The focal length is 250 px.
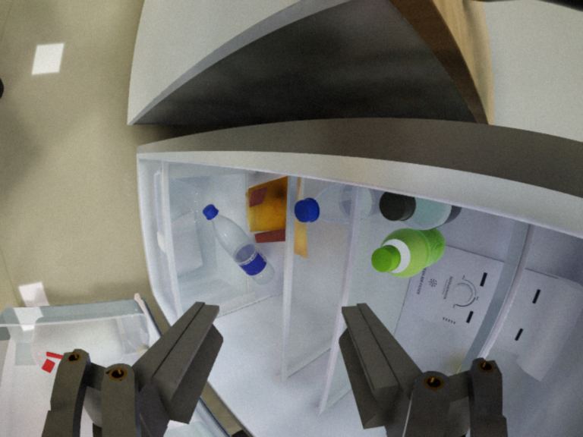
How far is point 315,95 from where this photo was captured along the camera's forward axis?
0.358m

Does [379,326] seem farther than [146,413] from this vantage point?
Yes

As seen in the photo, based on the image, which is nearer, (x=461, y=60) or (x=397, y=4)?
(x=397, y=4)

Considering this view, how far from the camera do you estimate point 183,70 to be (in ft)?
0.764

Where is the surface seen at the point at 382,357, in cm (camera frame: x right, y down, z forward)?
(3.1, 4.6, 7.2)

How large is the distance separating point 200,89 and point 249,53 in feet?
0.531

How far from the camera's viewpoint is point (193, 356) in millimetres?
76

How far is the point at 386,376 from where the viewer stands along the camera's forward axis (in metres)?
0.063

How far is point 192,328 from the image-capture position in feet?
0.296

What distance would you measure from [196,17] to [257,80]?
10.9cm

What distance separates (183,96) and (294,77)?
0.655 feet

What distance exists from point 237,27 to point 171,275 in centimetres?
58.7

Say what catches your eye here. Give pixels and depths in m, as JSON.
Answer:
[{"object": "clear water bottle", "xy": [224, 234], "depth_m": 0.588}]

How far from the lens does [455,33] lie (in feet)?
0.365

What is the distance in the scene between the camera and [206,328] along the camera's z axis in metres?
0.093

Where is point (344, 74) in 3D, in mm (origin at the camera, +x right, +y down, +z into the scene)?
(57, -155, 241)

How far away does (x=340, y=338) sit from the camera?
0.114 m

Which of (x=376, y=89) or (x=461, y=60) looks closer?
(x=461, y=60)
